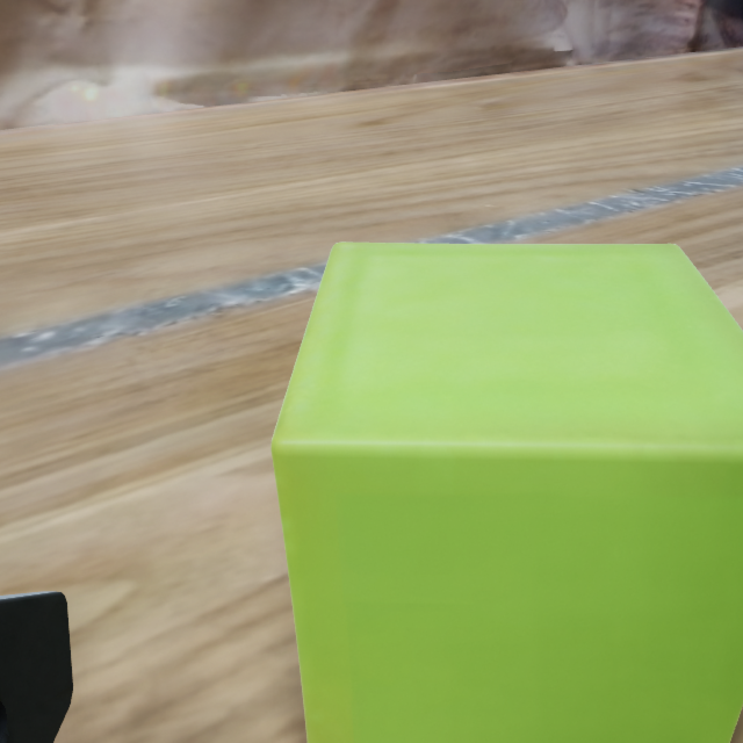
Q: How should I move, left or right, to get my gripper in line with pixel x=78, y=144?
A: Left.
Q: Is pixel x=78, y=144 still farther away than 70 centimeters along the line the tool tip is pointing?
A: No.
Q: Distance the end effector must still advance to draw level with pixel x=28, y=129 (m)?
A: 0.340 meters.
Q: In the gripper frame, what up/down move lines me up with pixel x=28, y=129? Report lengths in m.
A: Up by 0.116 meters.
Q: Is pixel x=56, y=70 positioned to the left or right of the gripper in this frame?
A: Left.
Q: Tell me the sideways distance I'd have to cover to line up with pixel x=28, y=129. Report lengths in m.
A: Left by 0.218 meters.
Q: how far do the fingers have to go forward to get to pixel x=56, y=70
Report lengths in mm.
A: 350 millimeters.
